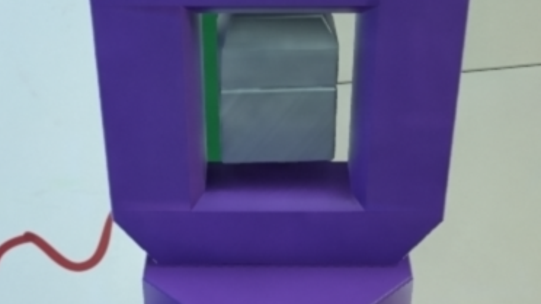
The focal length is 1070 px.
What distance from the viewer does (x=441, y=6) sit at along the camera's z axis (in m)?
0.068

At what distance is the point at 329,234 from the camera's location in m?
0.078

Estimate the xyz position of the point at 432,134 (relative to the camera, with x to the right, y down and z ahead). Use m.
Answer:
(0.011, -0.001, 0.073)

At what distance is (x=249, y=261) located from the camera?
79 mm

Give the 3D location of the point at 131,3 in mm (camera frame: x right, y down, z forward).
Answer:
(-9, -9, 68)

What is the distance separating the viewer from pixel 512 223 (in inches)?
16.41

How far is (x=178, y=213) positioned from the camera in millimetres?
77

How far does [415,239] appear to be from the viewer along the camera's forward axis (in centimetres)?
7.8

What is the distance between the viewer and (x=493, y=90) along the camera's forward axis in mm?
503

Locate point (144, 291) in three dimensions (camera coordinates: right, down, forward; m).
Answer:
(-0.009, 0.010, 0.079)

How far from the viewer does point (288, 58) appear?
0.071 meters

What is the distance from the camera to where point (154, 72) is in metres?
0.070
